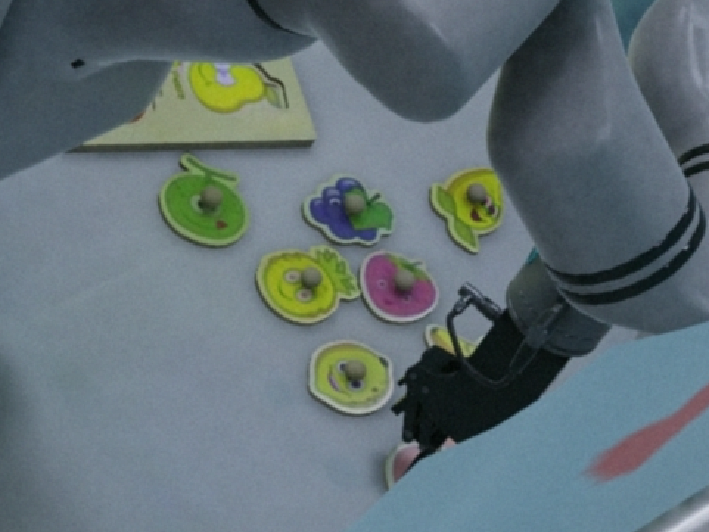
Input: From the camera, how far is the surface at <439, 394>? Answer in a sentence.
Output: In this image, the depth of the surface at <439, 394> is roughly 1.68 metres.
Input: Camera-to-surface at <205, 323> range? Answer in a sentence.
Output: The surface at <205, 323> lies at roughly 1.75 metres from the camera.
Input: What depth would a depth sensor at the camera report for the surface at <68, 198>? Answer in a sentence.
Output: The distance between the lens and the surface at <68, 198> is 1.76 metres.
